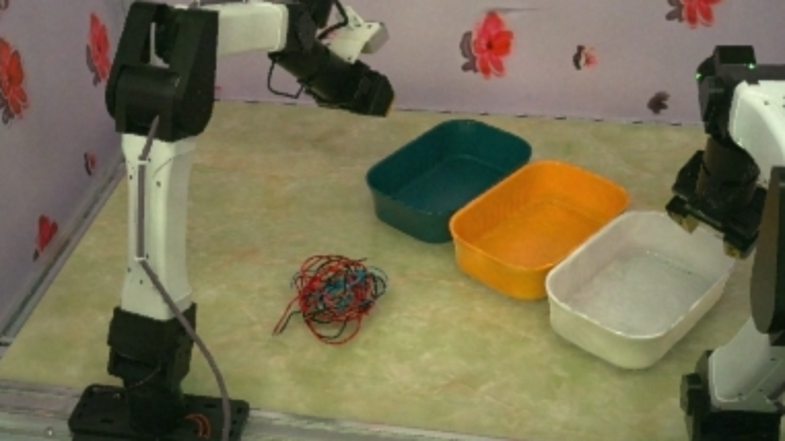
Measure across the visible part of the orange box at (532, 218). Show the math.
Actual size ≈ 14.1 cm
Endpoints: (496, 184), (570, 255)
Apparent size = √((570 − 496)² + (255 − 184)²) = 103 px
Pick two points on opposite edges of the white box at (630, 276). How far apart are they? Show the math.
Actual size ≈ 17.0 cm
Endpoints: (591, 237), (685, 331)
Apparent size = √((685 − 591)² + (331 − 237)²) = 133 px
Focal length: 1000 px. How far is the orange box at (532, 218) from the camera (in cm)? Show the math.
Depth = focal length × actual size / apparent size = 1000 × 14.1 / 103 = 136.9 cm
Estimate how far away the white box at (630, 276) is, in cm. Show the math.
Depth = focal length × actual size / apparent size = 1000 × 17.0 / 133 = 127.8 cm
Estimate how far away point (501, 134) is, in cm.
151.6
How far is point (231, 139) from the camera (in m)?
1.66
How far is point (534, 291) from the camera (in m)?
1.28
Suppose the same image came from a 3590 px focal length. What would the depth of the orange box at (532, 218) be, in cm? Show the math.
Depth = focal length × actual size / apparent size = 3590 × 14.1 / 103 = 491.4 cm
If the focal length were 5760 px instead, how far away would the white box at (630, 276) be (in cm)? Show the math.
Depth = focal length × actual size / apparent size = 5760 × 17.0 / 133 = 736.2 cm
